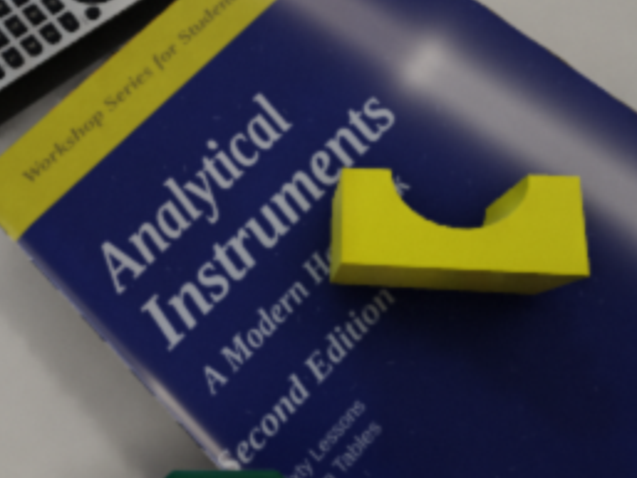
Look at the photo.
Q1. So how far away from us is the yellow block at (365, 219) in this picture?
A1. 14.0 centimeters.

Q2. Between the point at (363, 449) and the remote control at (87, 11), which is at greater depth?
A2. The remote control at (87, 11).

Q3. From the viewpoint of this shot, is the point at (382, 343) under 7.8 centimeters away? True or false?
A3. False.

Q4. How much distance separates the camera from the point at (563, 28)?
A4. 27.3 centimeters.

